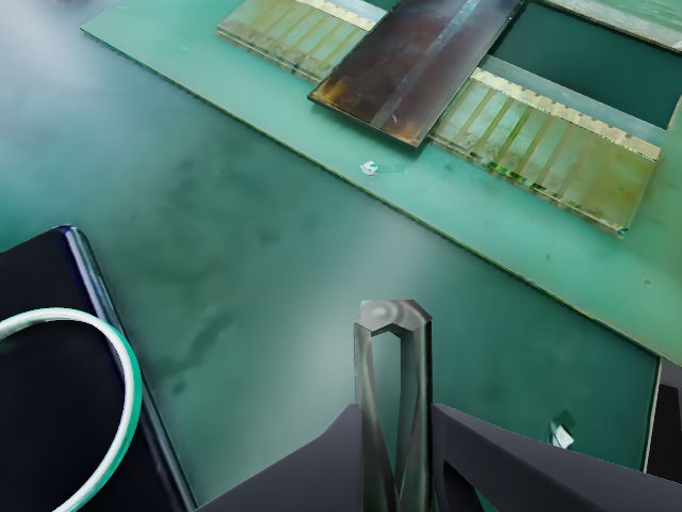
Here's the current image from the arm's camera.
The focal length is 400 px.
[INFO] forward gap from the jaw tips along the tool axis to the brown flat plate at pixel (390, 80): 15.1 centimeters
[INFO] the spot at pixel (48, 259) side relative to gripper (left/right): Left
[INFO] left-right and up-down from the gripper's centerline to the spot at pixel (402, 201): Right: 1.8 centimeters; up: 5.3 centimeters
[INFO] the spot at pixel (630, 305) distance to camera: 18.1 centimeters
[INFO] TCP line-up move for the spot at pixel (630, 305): Right: 11.8 centimeters; up: 0.7 centimeters
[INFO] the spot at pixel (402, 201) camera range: 20.6 centimeters
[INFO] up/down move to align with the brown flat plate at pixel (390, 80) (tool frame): Up: 12.1 centimeters
